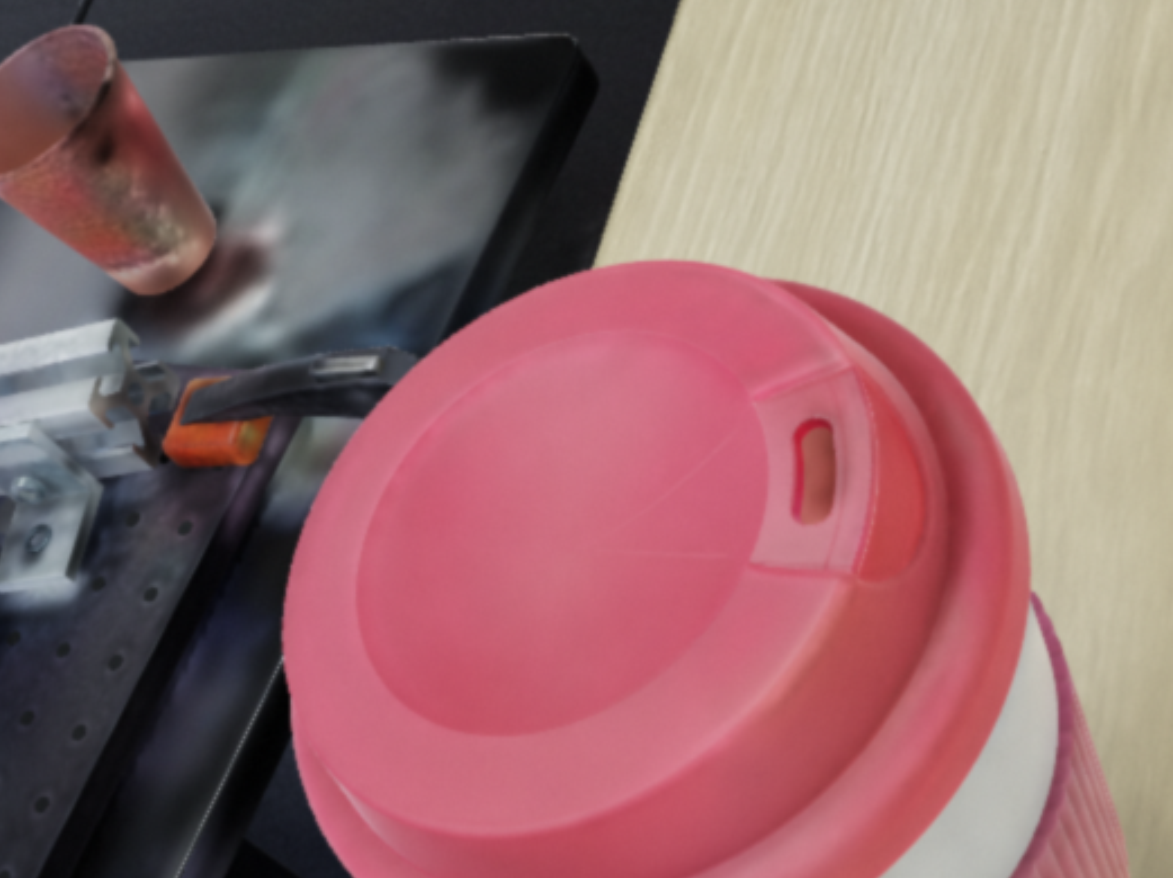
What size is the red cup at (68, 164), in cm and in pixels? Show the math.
True size ~ 9.8 cm
Edge pixels: (7, 58), (144, 294)
Size in pixels = sqrt((144 - 7)**2 + (294 - 58)**2) = 273 px
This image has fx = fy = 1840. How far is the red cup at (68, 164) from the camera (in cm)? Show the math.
Distance from the camera = focal length * true size / size in pixels = 1840 * 9.8 / 273 = 66.1 cm
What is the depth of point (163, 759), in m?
0.577
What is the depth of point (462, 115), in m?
0.668
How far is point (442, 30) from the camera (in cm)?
198.1
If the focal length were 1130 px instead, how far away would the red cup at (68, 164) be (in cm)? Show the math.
Distance from the camera = focal length * true size / size in pixels = 1130 * 9.8 / 273 = 40.6 cm
